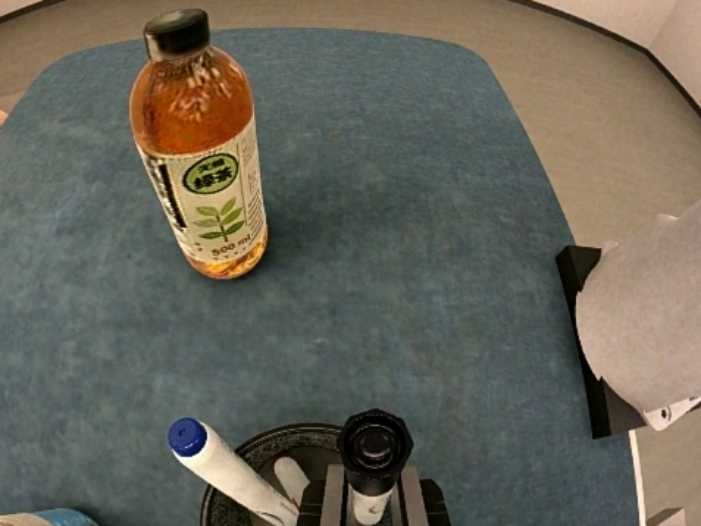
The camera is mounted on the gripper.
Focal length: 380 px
If I drew a straight line from the amber drink bottle near column 205, row 119 to the white marker near column 200, row 440, how long would it be?

12.9 centimetres

What's the distance from my viewpoint to the amber drink bottle near column 205, row 119?

15.1 centimetres

Which is farther away in this picture, the spot at column 615, row 348 or the jar near column 71, row 520?

the spot at column 615, row 348

Work out how far the white marker near column 200, row 440 is from the camera's viewpoint.

9.7 centimetres

distance camera the spot at column 565, row 174

152.6 centimetres

The spot at column 297, row 163 is less than 78 centimetres from camera, true?

yes

How far off is the spot at column 385, row 184 from whoever took this picture?

34.0 centimetres

